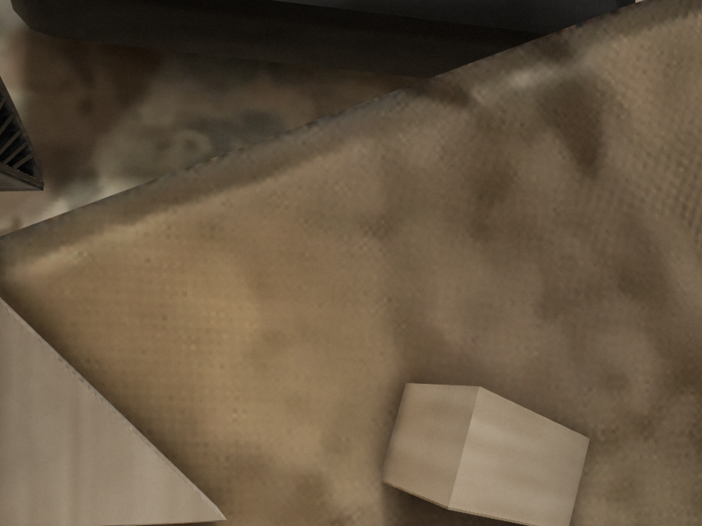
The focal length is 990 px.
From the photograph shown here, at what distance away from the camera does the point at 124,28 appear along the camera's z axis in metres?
0.90

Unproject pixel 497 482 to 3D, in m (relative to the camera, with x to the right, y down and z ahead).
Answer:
(0.030, 0.045, 0.204)

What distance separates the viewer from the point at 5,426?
0.20 meters

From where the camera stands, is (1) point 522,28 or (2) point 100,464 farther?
(1) point 522,28

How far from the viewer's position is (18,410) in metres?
0.20

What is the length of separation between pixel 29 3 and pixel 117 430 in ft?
2.44

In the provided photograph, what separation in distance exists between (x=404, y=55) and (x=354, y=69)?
0.07m

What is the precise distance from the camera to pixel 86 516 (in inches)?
7.74

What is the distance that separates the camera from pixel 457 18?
880 millimetres

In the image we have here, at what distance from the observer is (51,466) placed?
7.72 inches

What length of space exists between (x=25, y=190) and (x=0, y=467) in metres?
0.06

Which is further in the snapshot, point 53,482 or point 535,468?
point 535,468

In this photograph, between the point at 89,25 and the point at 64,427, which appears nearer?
the point at 64,427

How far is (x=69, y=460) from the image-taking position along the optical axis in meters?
0.20

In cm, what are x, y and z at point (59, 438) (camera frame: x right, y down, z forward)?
(-5.8, 3.5, 19.7)

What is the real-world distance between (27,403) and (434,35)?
74.9cm

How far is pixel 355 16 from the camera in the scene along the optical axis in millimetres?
867
